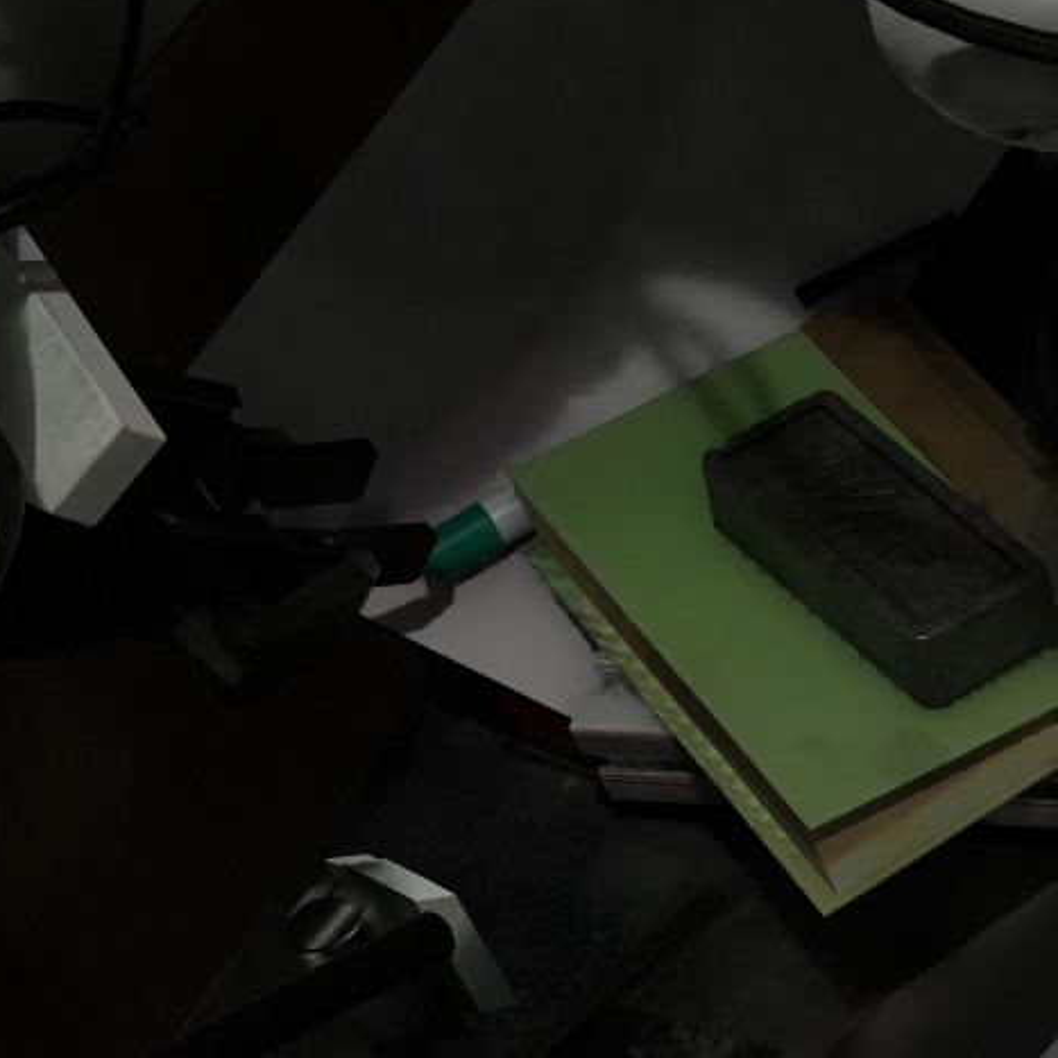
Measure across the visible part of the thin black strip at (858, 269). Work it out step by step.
Actual size ≈ 5.7 cm
Edges: (799, 299), (958, 221)
Size in the image = √((958 - 799)² + (299 - 221)²) = 177 px
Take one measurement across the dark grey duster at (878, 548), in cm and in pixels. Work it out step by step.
Actual size ≈ 5.6 cm
Edges: (818, 618), (940, 478)
Size in the image = √((940 - 818)² + (618 - 478)²) = 186 px
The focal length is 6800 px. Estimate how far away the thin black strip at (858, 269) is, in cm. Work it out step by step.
Depth = focal length · actual size / size in the image = 6800 · 5.7 / 177 = 219.0 cm
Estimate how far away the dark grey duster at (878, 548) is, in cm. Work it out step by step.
Depth = focal length · actual size / size in the image = 6800 · 5.6 / 186 = 204.7 cm
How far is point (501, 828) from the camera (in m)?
2.177
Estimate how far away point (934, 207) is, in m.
2.220
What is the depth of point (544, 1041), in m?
2.110
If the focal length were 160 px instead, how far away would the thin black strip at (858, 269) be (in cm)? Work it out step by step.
Depth = focal length · actual size / size in the image = 160 · 5.7 / 177 = 5.2 cm
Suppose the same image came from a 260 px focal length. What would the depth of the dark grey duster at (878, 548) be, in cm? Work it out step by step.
Depth = focal length · actual size / size in the image = 260 · 5.6 / 186 = 7.8 cm
